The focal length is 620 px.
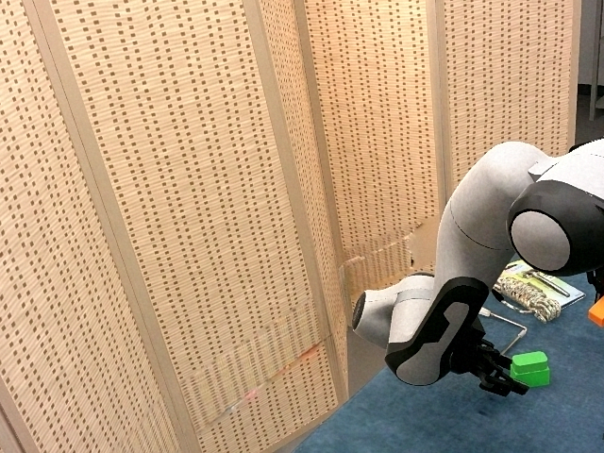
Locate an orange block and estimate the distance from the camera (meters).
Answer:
[601,309], 1.060 meters

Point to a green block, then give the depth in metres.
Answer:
(529, 366), 1.115 metres

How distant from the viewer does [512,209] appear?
2.098ft

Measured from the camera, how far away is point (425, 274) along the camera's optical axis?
3.273 ft

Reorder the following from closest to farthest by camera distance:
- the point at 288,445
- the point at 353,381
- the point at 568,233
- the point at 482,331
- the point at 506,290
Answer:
the point at 568,233, the point at 482,331, the point at 506,290, the point at 288,445, the point at 353,381

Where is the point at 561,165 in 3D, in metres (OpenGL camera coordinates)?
(0.275, 0.064, -0.650)

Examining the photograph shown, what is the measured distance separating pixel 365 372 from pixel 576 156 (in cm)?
178.2

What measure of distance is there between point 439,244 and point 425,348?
163 mm

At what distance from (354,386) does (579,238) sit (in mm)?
1778

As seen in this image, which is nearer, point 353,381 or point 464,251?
point 464,251

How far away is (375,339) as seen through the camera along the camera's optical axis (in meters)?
1.043

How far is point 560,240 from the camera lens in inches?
23.53

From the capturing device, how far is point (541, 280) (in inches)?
54.72

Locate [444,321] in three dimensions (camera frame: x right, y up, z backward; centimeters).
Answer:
(19.6, -12.9, -84.2)

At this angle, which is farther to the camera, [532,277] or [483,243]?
[532,277]

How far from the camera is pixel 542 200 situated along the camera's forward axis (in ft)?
1.992

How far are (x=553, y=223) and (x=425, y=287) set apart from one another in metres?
0.395

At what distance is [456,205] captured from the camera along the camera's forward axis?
77.8 centimetres

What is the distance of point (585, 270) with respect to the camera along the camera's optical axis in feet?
2.001
